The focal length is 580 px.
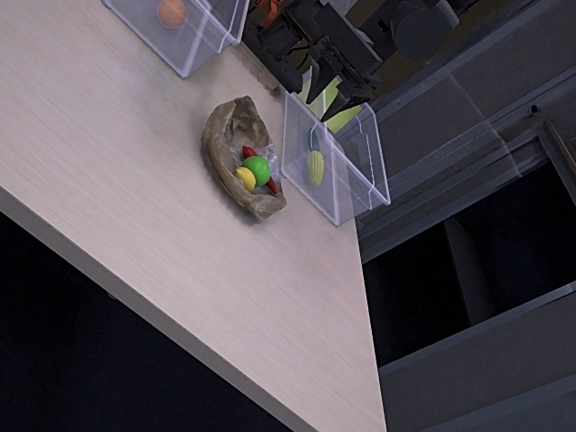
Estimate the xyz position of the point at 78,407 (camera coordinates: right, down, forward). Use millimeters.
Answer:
(-470, 428, 1294)

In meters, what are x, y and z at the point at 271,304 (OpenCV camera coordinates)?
(-0.021, 0.113, 0.746)

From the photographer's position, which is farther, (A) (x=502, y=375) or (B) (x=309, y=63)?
(B) (x=309, y=63)

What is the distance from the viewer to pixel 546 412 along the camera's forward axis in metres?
1.901

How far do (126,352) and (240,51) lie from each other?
834 mm

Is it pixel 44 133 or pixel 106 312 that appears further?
pixel 106 312

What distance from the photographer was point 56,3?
2.316 ft

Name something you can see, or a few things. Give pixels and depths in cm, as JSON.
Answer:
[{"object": "brown paper bag", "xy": [218, 142], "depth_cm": 77.8}]

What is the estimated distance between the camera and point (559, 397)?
1.844 metres

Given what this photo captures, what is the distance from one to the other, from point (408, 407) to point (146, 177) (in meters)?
1.809

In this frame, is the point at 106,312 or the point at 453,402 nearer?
the point at 106,312

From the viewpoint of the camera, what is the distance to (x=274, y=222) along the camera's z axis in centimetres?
86.5

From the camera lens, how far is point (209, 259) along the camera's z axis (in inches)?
27.11

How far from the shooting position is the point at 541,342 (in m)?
2.002

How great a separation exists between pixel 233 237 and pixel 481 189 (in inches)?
83.12

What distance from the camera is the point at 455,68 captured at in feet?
8.232

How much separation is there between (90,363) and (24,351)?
17.0 centimetres

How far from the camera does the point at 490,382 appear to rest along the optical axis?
2.036 metres
